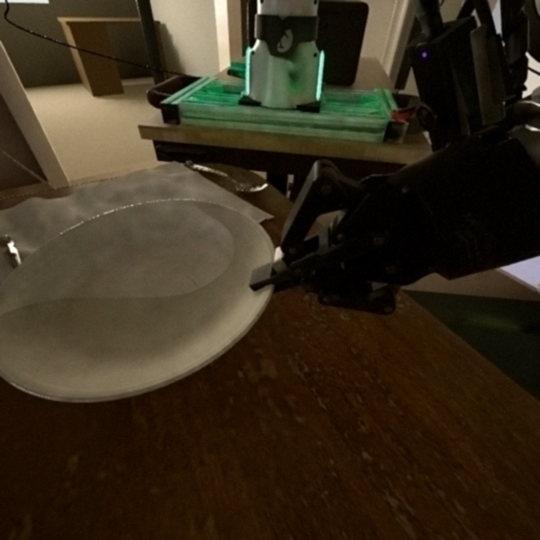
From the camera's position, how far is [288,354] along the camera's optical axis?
269 millimetres

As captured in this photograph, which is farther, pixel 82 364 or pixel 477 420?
pixel 477 420

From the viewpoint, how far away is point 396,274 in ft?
0.638

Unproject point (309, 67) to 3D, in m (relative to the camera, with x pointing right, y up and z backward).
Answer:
(0.077, 0.396, -0.558)

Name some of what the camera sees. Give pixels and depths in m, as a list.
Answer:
- silver fork [6, 241]: 0.373 m
- white plate [99, 315]: 0.227 m
- silver spoon [249, 187]: 0.497 m

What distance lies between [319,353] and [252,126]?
51.2 cm

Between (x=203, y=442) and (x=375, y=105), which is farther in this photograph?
(x=375, y=105)

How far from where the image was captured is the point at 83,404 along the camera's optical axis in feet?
0.760

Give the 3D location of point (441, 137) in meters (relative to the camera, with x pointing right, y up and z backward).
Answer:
(0.128, 0.099, -0.213)

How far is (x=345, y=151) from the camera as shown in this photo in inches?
22.92

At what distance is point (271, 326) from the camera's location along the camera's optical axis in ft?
0.959

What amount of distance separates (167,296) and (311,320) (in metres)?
0.146

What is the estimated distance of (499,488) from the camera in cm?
19.8

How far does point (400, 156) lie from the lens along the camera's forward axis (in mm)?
571

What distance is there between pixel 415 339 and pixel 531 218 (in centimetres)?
18.4

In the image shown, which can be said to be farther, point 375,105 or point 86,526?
point 375,105

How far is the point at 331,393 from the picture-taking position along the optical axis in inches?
9.58

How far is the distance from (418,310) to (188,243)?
10.11 inches
